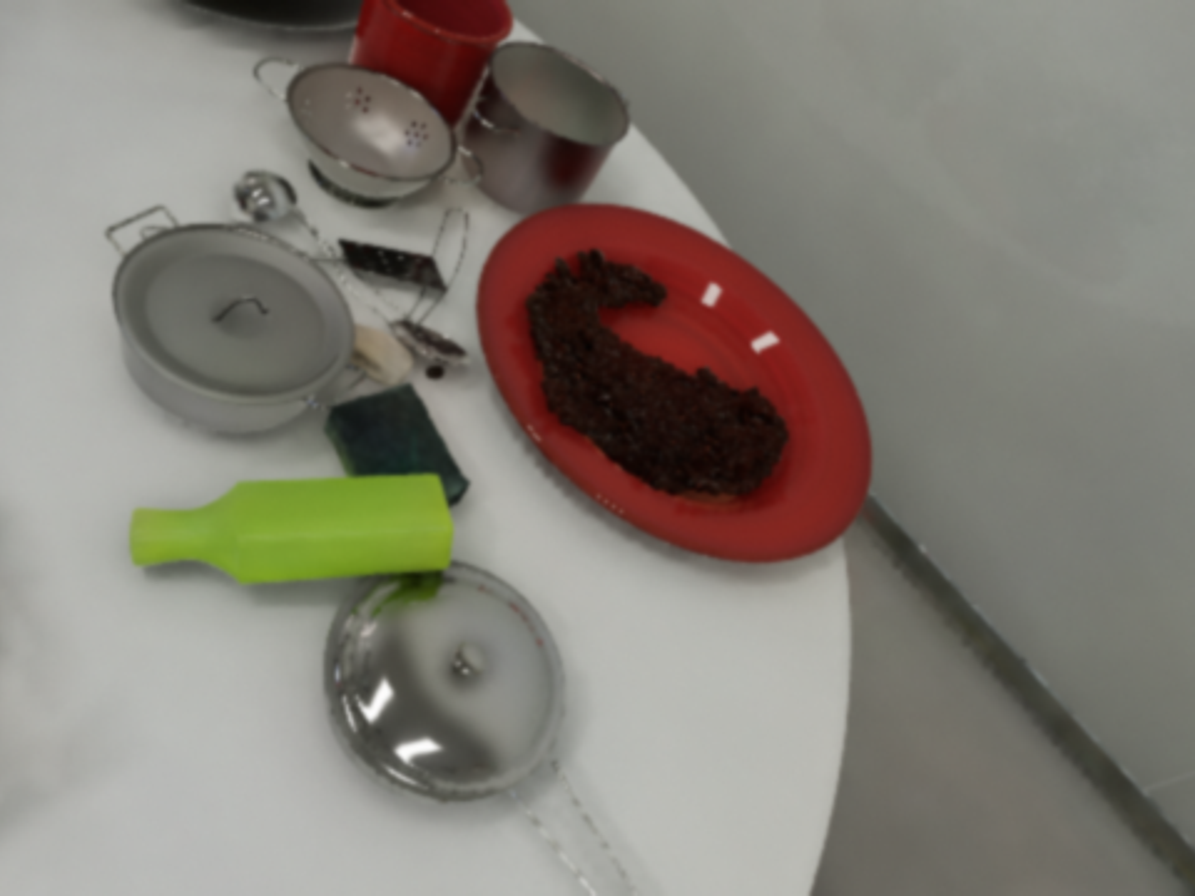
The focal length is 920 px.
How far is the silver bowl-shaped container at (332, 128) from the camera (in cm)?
56.0
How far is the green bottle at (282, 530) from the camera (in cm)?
34.3
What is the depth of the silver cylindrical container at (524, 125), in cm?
56.9
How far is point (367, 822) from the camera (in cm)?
33.9
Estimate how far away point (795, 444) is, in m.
0.563
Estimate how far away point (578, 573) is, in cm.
44.5
